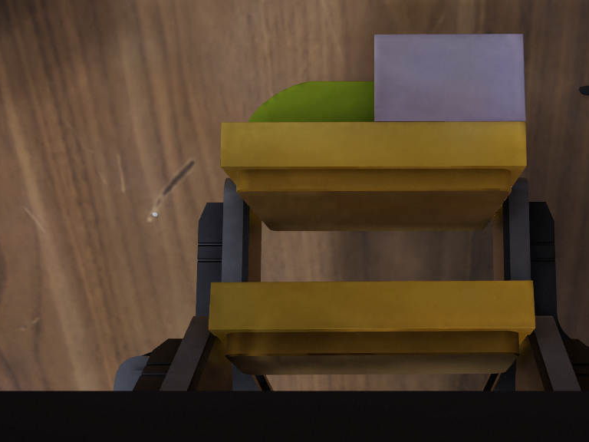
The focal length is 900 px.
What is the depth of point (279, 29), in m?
0.33
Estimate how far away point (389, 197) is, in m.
0.20
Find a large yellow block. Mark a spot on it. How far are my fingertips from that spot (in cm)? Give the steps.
Where the fingertips would meet: pixel (373, 357), depth ≈ 19.6 cm
Large yellow block: pixel (441, 192), depth ≈ 19.2 cm
Forward = object depth - fingertip depth = 19.2 - 19.6 = -0.4 cm
Right of the fingertips ≈ 1.5 cm
Down from the fingertips ≈ -3.6 cm
Total distance = √(forward² + right² + down²) = √((-0.4)² + 1.5² + (-3.6)²) = 3.9 cm
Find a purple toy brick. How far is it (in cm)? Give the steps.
Position in the image: (416, 83)
Edge pixels: (374, 77), (524, 77)
Apparent size = 524 - 374 = 150 px
Real size ≈ 3.2 cm
Distance from the camera = focal length × real size / apparent size = 900 × 3.2 / 150 = 19.2 cm
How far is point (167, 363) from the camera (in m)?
0.18
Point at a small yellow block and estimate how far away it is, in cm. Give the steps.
Position in the image: (282, 318)
Edge pixels: (208, 328), (535, 326)
Apparent size = √((535 - 208)² + (328 - 326)²) = 327 px
Real size ≈ 6.4 cm
Distance from the camera = focal length × real size / apparent size = 900 × 6.4 / 327 = 17.6 cm
